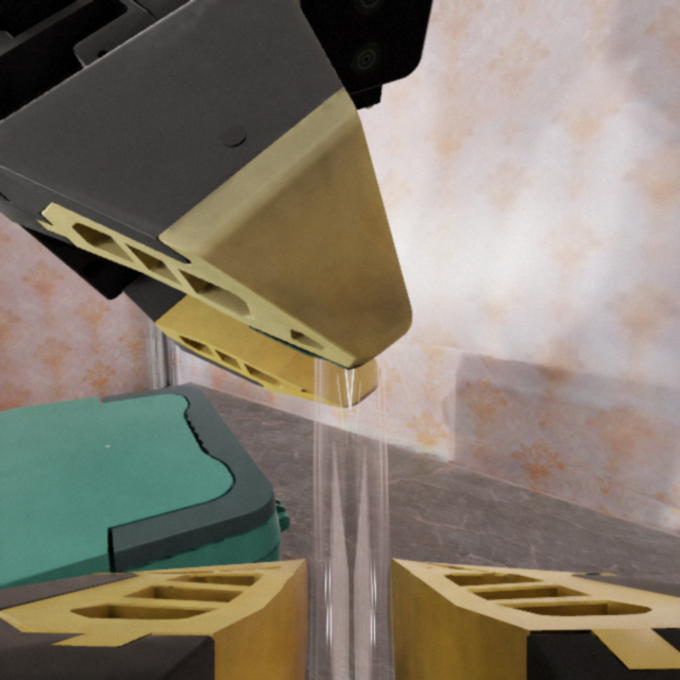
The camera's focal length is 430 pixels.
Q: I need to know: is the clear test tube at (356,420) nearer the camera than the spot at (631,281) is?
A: Yes.
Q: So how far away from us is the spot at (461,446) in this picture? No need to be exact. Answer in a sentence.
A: The photo places the spot at (461,446) at a depth of 57 centimeters.
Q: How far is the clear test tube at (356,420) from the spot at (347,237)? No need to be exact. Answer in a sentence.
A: The clear test tube at (356,420) and the spot at (347,237) sit about 3 centimeters from each other.
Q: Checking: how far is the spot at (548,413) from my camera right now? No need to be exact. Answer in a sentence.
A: The camera sees the spot at (548,413) at a depth of 50 centimeters.
